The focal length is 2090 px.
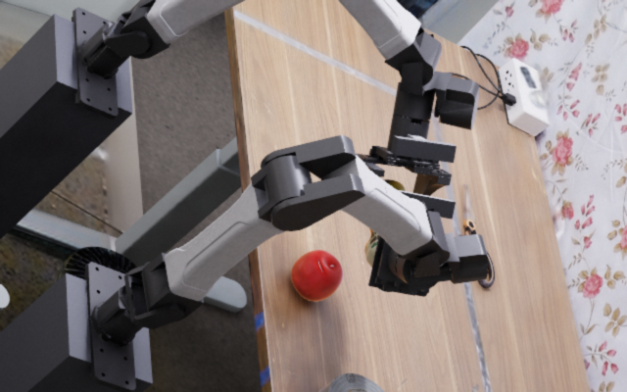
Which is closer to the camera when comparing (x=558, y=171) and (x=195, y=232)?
(x=558, y=171)

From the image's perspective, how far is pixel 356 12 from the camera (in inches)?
119.64

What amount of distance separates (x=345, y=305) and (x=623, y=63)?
863 millimetres

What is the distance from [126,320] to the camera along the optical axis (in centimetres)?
287.2

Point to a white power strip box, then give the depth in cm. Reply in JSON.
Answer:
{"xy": [524, 113], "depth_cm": 393.2}

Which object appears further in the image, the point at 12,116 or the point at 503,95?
the point at 503,95

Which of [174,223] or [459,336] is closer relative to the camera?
[459,336]

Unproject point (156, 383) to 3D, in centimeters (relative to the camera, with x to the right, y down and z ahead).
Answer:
(-32.0, 38.1, 423.9)

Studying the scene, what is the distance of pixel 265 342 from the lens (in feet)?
10.300

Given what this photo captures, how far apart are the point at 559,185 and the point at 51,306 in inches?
50.84

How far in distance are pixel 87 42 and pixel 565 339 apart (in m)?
1.041

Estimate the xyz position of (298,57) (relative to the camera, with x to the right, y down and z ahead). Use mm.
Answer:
(-26, -240, 3615)

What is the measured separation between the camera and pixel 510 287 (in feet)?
11.985

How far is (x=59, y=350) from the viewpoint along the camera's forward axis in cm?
287.4

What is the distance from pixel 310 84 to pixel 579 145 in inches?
23.33

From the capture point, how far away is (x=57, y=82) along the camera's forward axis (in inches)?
124.27

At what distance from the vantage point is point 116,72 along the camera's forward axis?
323.3 centimetres

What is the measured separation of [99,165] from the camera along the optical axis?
449.1cm
